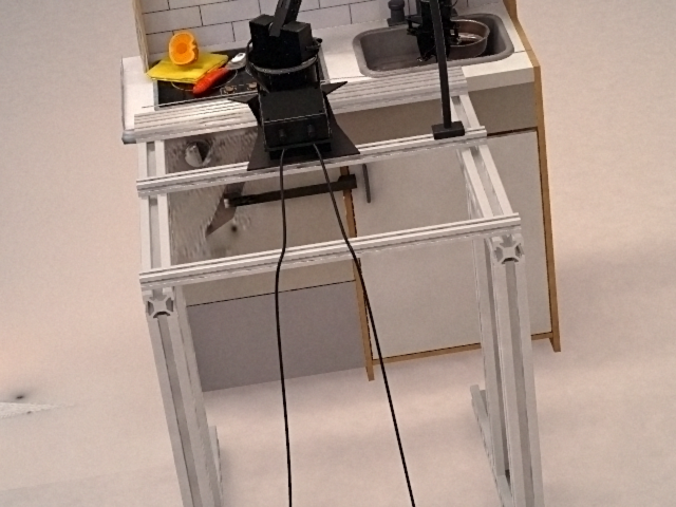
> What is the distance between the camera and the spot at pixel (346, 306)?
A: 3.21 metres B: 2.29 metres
A
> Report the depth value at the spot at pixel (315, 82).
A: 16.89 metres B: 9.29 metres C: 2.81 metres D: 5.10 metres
C
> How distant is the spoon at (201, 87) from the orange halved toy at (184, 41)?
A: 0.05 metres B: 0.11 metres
B
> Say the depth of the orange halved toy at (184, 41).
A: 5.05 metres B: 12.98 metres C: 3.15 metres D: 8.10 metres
C
